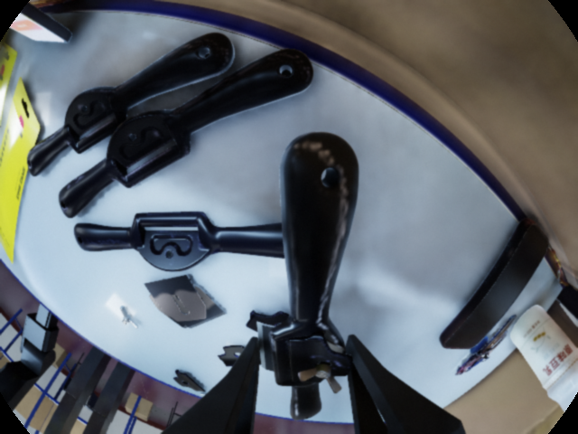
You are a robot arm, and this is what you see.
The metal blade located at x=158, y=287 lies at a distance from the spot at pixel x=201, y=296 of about 4 cm.
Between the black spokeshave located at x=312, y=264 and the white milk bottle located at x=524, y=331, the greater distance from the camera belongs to the white milk bottle.
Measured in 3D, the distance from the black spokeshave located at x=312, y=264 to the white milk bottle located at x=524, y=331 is 35 cm.
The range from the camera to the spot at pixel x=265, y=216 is 14 cm.
